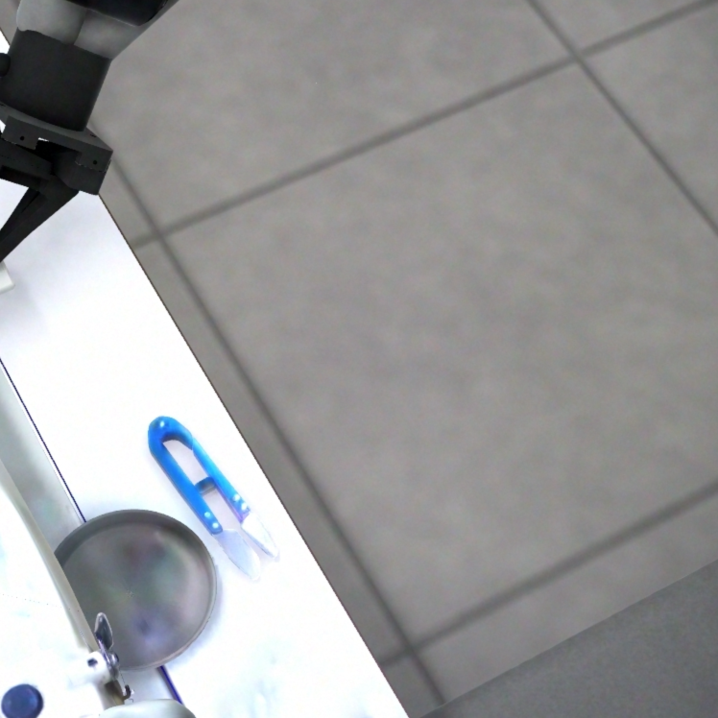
How far is the spot at pixel (579,636) away from the blue thread snips seen at (231,544)? 0.672 metres
Which is farther out, the spot at pixel (526,679) or the blue thread snips seen at (231,544)? the spot at pixel (526,679)
What's the camera depth reading for the spot at pixel (87,565)? 0.974 metres
Is it the case that the spot at pixel (597,664) lies farther from the camera than the spot at pixel (35,577)? (yes/no) yes
Along the viewing direction, how far away is the spot at pixel (579,636)? 1.574 metres
Are the camera and the spot at pixel (56,201) separated by more than 2 metres? (yes/no) no
How far into the scene is the spot at pixel (39,546), counting from the camera? 0.767 metres
The spot at pixel (526,679) and the spot at pixel (597,664): distance? 0.067 metres
